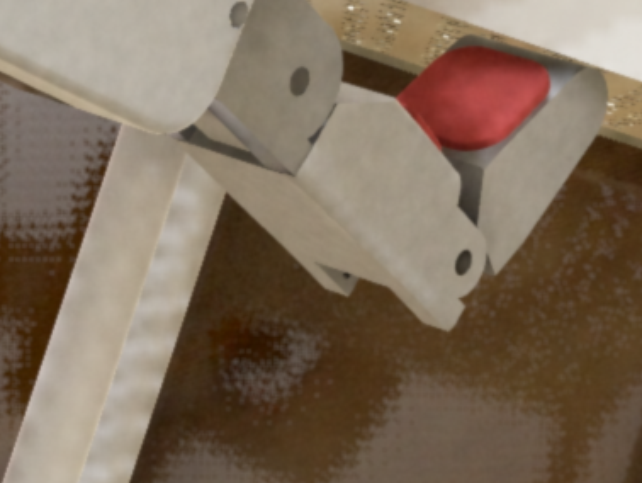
Input: Does point (624, 204) lie farther from the camera than point (425, 90)?
A. Yes B. No
Output: A.
Input: Of point (471, 80) and point (600, 269), which has the smaller depth?
A. point (471, 80) B. point (600, 269)
Output: A.
Input: Which object, point (180, 317) or point (4, 46), has more distance to the camera?
A. point (180, 317) B. point (4, 46)
Output: A.
Input: Using depth, how far is point (180, 317) from point (600, 269)?
A. 218 mm B. 146 mm
Output: B.
